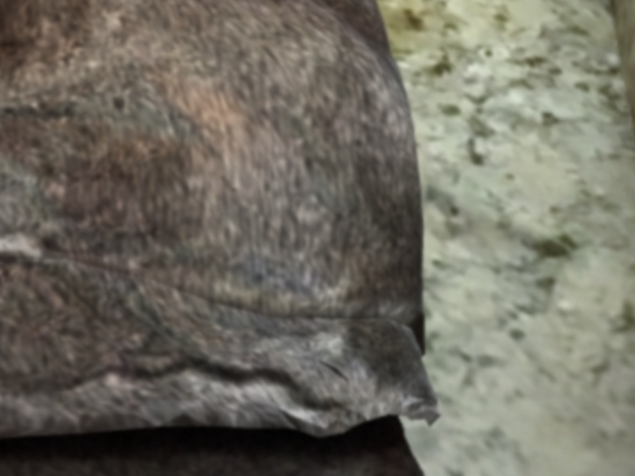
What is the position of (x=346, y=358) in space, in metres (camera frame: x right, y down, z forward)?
(0.007, 0.029, 0.534)

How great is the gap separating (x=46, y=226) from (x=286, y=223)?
0.060 m

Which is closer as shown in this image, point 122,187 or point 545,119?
point 122,187

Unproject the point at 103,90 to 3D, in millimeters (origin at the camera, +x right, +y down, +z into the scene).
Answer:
(-55, -38, 571)

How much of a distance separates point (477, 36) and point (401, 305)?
23.0 centimetres

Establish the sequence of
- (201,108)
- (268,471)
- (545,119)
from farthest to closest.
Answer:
1. (545,119)
2. (201,108)
3. (268,471)

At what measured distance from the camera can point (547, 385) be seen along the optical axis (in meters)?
0.658

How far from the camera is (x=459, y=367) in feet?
2.160

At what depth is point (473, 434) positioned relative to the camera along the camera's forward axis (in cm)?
64.1

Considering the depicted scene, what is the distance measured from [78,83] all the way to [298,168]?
61 mm

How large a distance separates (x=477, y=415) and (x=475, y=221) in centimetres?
8.0

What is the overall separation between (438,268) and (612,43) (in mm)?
133

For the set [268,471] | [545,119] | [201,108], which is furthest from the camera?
[545,119]

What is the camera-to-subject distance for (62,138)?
0.563 meters

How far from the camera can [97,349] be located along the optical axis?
533mm

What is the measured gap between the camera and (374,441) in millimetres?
534

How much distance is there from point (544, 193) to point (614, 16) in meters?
0.094

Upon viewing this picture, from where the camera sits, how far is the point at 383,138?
1.926ft

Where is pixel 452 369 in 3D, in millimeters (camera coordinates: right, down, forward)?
(40, 39, 658)

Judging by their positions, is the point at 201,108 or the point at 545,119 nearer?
the point at 201,108

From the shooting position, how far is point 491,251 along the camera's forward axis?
69.4 cm

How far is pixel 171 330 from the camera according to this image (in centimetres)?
53.6

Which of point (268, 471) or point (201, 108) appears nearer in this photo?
point (268, 471)
